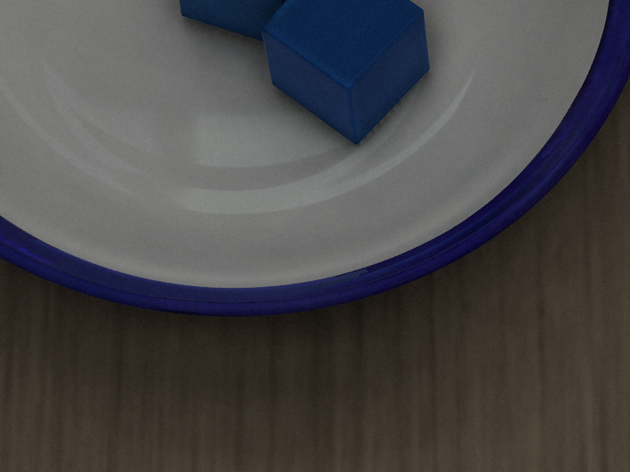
Question: Say how far the point at (555, 428) is from the blue block seen at (335, 74).
Answer: 7.0cm

Question: Say the depth of the blue block seen at (335, 74).
Answer: 51.3cm

Question: Give the depth of the point at (116, 295) relative to the camera.
Answer: 48.9cm

Question: Looking at this photo, what's the depth of the point at (542, 383)?
Answer: 52.3cm

Question: If you measured straight from the point at (59, 159) to the point at (542, 383) with a ruler, what would you get?
Answer: 8.9cm

Question: For this image, determine the depth of the point at (59, 159).
Answer: 52.7cm

Question: For this image, determine the depth of the point at (555, 428).
Answer: 52.0cm

